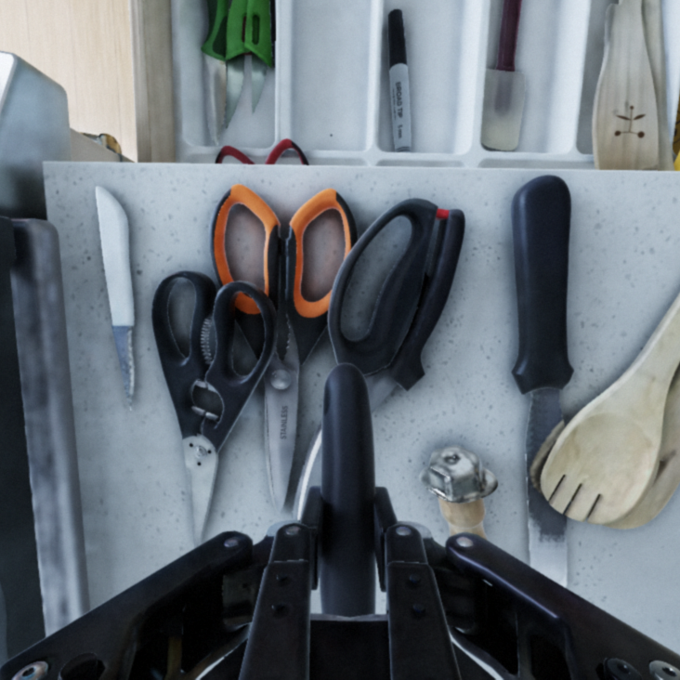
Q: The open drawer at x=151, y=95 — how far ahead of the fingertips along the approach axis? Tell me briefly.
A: I'd say 0.093 m.
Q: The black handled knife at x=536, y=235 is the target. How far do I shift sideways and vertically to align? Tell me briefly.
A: Just 0.112 m to the right and 0.142 m up.
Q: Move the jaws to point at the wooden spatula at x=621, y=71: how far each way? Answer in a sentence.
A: Move 0.257 m to the right and 0.335 m up to align with the wooden spatula at x=621, y=71.
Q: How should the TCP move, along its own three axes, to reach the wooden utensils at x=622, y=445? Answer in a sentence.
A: Shift 0.182 m to the right, 0.012 m up and 0.061 m forward.
